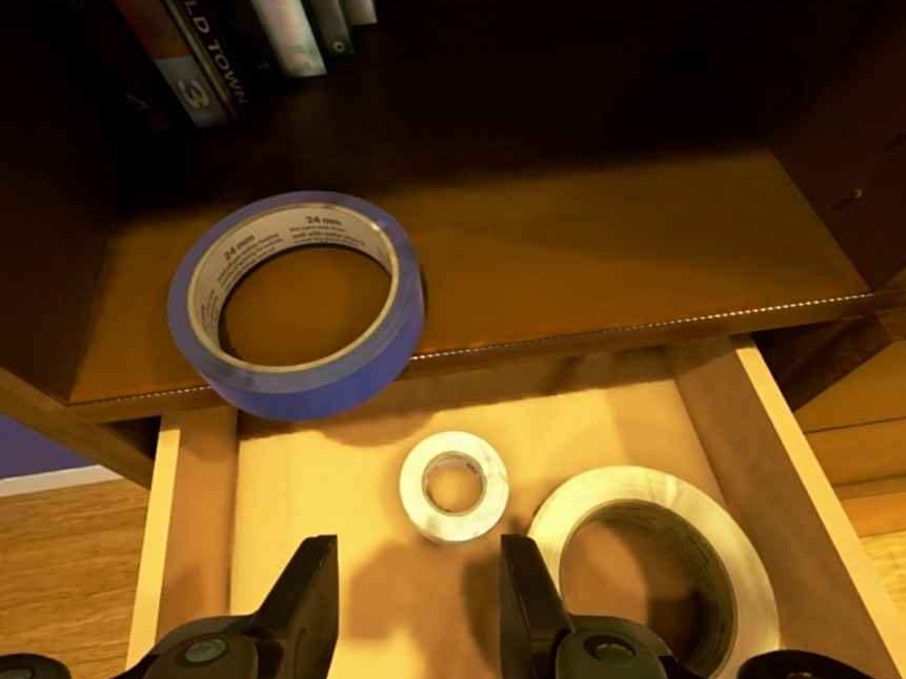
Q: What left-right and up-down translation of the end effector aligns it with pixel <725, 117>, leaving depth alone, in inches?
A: right: 6.2, up: 6.7
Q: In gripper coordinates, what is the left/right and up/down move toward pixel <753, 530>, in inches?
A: right: 6.6, down: 1.8
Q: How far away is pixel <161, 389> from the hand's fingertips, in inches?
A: 5.7
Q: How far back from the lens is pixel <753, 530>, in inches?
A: 10.6
